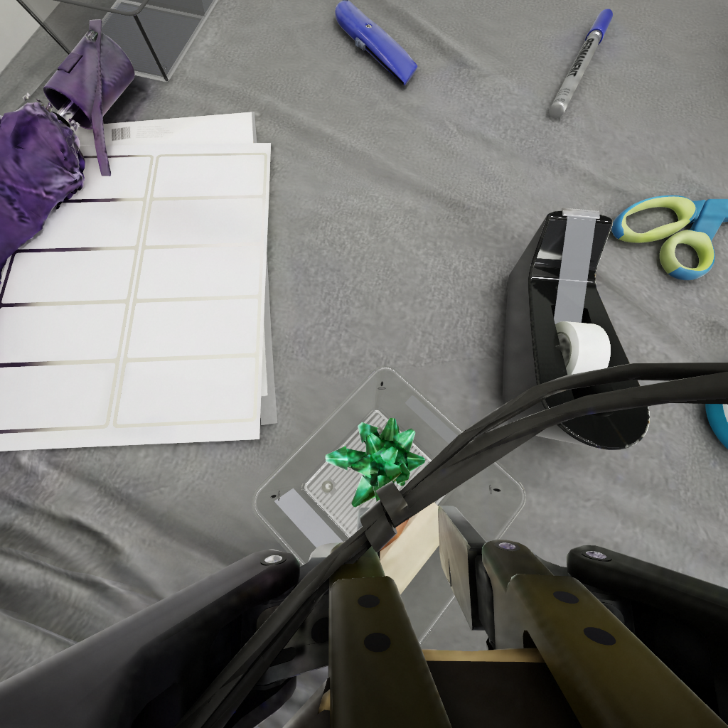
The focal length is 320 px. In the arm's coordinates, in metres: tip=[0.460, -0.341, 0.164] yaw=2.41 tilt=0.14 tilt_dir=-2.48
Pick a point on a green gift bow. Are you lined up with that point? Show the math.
Green gift bow: at (382, 463)
Spot straight below the gripper: (386, 505)
Error right in the picture ~ -0.002 m
Error up in the picture ~ 0.024 m
Picture right, in the arm's axes = (cos(yaw), sin(yaw)) = (cos(2.41), sin(2.41)) = (-0.744, 0.668)
Picture up, in the arm's axes = (-sin(yaw), cos(yaw)) = (-0.668, -0.744)
Move = error right * picture right + error up * picture up = -0.002 * (-0.744, 0.668) + 0.024 * (-0.668, -0.744) = (-0.015, -0.019) m
New position = tip + move = (0.460, -0.341) + (-0.015, -0.019) = (0.445, -0.360) m
Length of the move = sqrt((-0.015)**2 + (-0.019)**2) = 0.024 m
Lined up (within 0.02 m)? 0.024 >= 0.02, so no
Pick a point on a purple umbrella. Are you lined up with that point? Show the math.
Purple umbrella: at (47, 154)
Spot straight below the gripper: (386, 505)
Error right in the picture ~ -0.271 m
Error up in the picture ~ 0.266 m
Picture right, in the arm's axes = (cos(yaw), sin(yaw)) = (cos(2.41), sin(2.41)) = (-0.744, 0.668)
Picture up, in the arm's axes = (-sin(yaw), cos(yaw)) = (-0.668, -0.744)
Move = error right * picture right + error up * picture up = -0.271 * (-0.744, 0.668) + 0.266 * (-0.668, -0.744) = (0.024, -0.379) m
New position = tip + move = (0.460, -0.341) + (0.024, -0.379) = (0.484, -0.720) m
Length of the move = sqrt(0.024**2 + (-0.379)**2) = 0.380 m
Lined up (within 0.02 m)? 0.380 >= 0.02, so no
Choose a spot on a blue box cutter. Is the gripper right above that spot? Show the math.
Blue box cutter: at (391, 54)
Spot straight below the gripper: (386, 505)
Error right in the picture ~ 0.015 m
Error up in the picture ~ 0.434 m
Picture right, in the arm's axes = (cos(yaw), sin(yaw)) = (cos(2.41), sin(2.41)) = (-0.744, 0.668)
Picture up, in the arm's axes = (-sin(yaw), cos(yaw)) = (-0.668, -0.744)
Move = error right * picture right + error up * picture up = 0.015 * (-0.744, 0.668) + 0.434 * (-0.668, -0.744) = (-0.301, -0.313) m
New position = tip + move = (0.460, -0.341) + (-0.301, -0.313) = (0.159, -0.654) m
Length of the move = sqrt((-0.301)**2 + (-0.313)**2) = 0.434 m
Lined up (within 0.02 m)? 0.434 >= 0.02, so no
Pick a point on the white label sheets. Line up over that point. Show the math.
White label sheets: at (131, 259)
Spot straight below the gripper: (386, 505)
Error right in the picture ~ -0.209 m
Error up in the picture ~ 0.190 m
Picture right, in the arm's axes = (cos(yaw), sin(yaw)) = (cos(2.41), sin(2.41)) = (-0.744, 0.668)
Picture up, in the arm's axes = (-sin(yaw), cos(yaw)) = (-0.668, -0.744)
Move = error right * picture right + error up * picture up = -0.209 * (-0.744, 0.668) + 0.190 * (-0.668, -0.744) = (0.029, -0.281) m
New position = tip + move = (0.460, -0.341) + (0.029, -0.281) = (0.489, -0.622) m
Length of the move = sqrt(0.029**2 + (-0.281)**2) = 0.282 m
Already lined up (within 0.02 m)? 0.282 >= 0.02, so no
